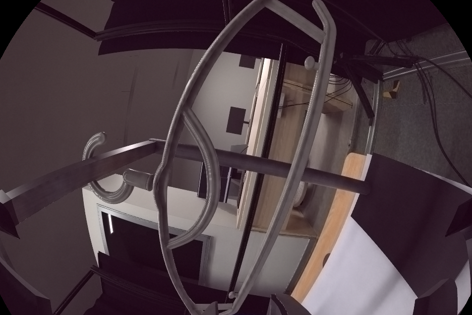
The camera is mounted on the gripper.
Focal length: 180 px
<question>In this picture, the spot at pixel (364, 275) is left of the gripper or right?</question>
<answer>Right</answer>
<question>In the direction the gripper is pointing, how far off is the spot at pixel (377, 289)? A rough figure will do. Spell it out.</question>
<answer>Four centimetres</answer>
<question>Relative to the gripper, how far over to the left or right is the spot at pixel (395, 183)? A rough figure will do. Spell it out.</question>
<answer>Right by twenty-two centimetres</answer>
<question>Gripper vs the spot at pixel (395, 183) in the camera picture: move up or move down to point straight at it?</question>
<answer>Up</answer>
